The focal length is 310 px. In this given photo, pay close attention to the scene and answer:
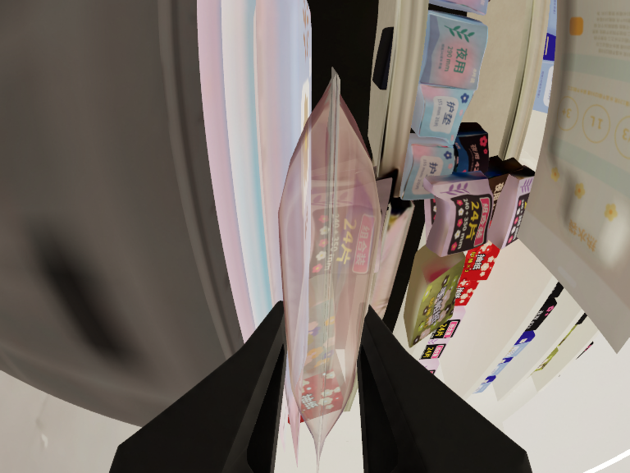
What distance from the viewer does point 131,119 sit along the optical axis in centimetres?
8.0

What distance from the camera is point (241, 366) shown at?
0.07 metres

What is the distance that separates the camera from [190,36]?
3.50 inches

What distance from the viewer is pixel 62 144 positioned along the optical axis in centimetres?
8.3

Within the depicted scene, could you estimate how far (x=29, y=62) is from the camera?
6.5cm

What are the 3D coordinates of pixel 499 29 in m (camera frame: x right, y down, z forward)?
(0.422, -0.473, 0.505)

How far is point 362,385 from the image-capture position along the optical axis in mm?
91

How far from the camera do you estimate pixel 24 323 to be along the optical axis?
0.15 m

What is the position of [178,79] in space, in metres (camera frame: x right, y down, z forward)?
(-0.045, -0.052, 0.086)

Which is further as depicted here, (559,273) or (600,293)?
(559,273)

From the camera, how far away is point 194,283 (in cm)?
11.7

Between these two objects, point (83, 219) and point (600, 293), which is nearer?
point (83, 219)

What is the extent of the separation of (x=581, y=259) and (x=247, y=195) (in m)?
0.29

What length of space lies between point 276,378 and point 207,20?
0.12 meters

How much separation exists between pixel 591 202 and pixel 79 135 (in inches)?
13.44

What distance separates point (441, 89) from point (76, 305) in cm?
55.3

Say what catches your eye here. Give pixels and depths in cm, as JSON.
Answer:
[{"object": "black pad pack", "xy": [466, 158], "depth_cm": 52.9}, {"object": "small pad pack", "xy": [437, 110], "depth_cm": 46.8}]

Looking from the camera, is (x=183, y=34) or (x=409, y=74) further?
(x=409, y=74)
